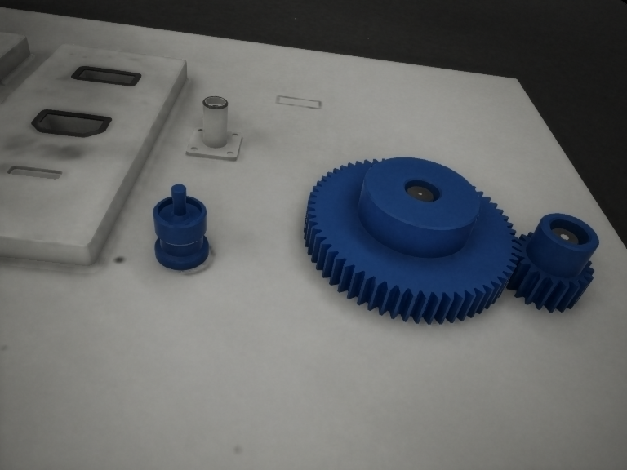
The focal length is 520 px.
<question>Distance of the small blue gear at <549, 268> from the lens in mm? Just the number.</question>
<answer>138</answer>
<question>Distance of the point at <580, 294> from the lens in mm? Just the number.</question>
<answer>141</answer>
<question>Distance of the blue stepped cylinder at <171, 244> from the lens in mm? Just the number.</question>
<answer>132</answer>
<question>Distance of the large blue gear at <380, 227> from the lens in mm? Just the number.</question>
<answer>138</answer>
